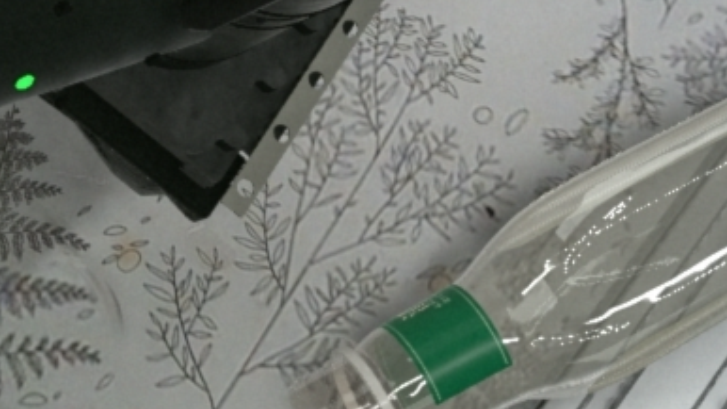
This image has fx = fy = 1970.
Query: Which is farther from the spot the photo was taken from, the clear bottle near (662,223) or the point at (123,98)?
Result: The clear bottle near (662,223).
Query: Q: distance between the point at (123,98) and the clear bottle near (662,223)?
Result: roughly 18.2 cm
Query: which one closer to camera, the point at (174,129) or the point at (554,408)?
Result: I'd say the point at (174,129).
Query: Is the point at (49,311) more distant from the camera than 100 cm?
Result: No
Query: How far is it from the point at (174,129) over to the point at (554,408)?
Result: roughly 19.5 cm
